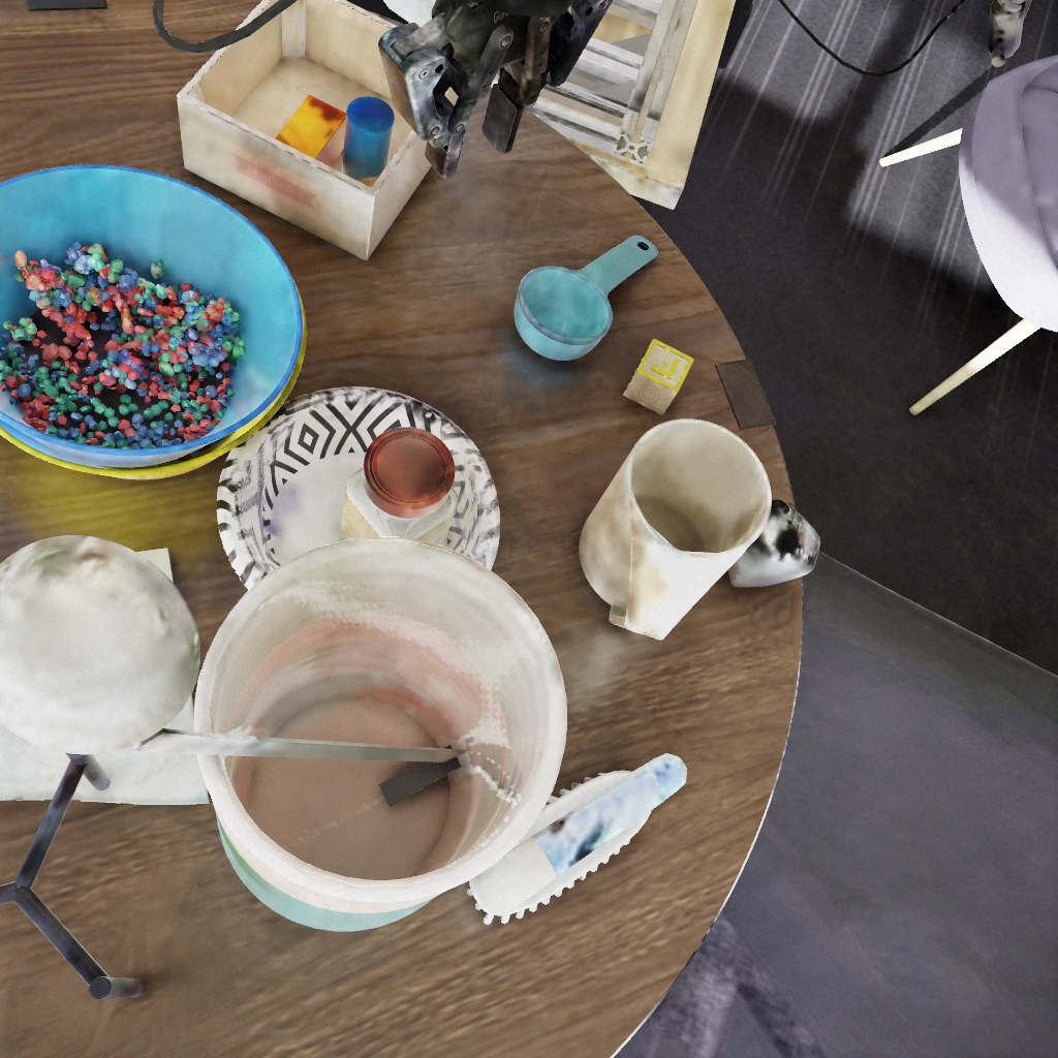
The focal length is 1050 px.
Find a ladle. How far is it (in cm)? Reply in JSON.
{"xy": [65, 647], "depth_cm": 27.7}
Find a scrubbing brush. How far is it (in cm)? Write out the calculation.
Location: (608, 807)
Edges: (475, 907), (676, 756)
Size in pixels = √((676 - 475)² + (907 - 756)²) = 251 px
Actual size ≈ 12.2 cm
Distance = focal length · actual size / size in pixels = 1050 · 12.2 / 251 = 51.0 cm
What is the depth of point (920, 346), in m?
2.125
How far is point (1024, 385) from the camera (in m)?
2.146
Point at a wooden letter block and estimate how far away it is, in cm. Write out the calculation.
Location: (670, 372)
Edges: (644, 406), (673, 348)
Size in pixels = √((673 - 644)² + (406 - 348)²) = 65 px
Actual size ≈ 4.1 cm
Distance = focal length · actual size / size in pixels = 1050 · 4.1 / 65 = 66.2 cm
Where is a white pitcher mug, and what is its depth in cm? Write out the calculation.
Location: (691, 465)
Edges: (598, 595), (742, 441)
Size in pixels = √((742 - 598)² + (595 - 441)²) = 211 px
Actual size ≈ 12.0 cm
Distance = focal length · actual size / size in pixels = 1050 · 12.0 / 211 = 59.7 cm
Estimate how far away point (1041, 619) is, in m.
1.926
